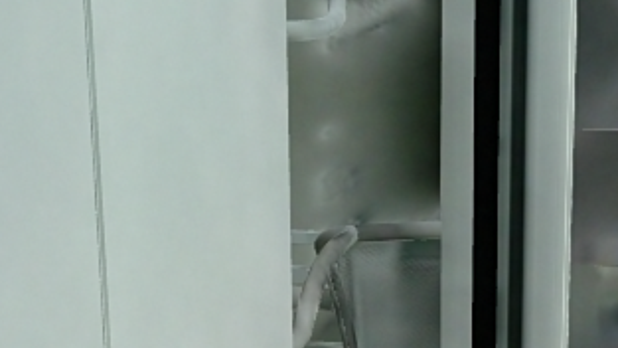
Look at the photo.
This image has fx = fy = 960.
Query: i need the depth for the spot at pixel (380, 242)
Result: Approximately 1.554 m.
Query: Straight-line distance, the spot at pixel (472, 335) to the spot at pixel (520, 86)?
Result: Close to 0.021 m.
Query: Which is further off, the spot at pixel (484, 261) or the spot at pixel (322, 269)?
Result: The spot at pixel (322, 269), by depth.
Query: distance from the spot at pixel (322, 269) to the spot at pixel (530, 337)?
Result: roughly 1.361 m
